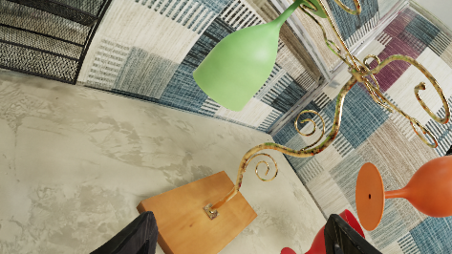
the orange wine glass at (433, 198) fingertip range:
22cm
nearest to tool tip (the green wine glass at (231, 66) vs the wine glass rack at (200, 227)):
The green wine glass
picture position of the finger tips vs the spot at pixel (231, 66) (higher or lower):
Lower
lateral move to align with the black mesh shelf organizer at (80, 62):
Left by 21cm
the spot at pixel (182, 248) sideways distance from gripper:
Left by 8cm
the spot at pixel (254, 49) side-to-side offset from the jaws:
Right by 1cm
